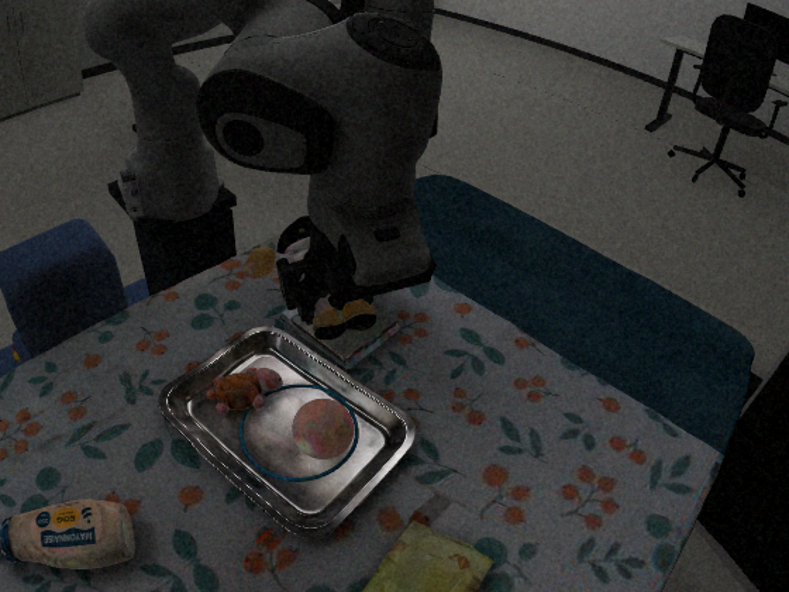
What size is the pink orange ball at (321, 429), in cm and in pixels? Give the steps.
True size ≈ 6.1 cm
Endpoints: (291, 429), (353, 429)
Size in pixels = 353 − 291 = 62 px
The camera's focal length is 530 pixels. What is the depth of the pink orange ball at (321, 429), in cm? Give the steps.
Depth = focal length × true size / size in pixels = 530 × 6.1 / 62 = 52.1 cm
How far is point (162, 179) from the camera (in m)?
0.780
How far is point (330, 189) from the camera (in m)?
0.409
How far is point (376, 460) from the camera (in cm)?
52.5
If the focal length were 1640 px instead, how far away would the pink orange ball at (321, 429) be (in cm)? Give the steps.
Depth = focal length × true size / size in pixels = 1640 × 6.1 / 62 = 161.4 cm
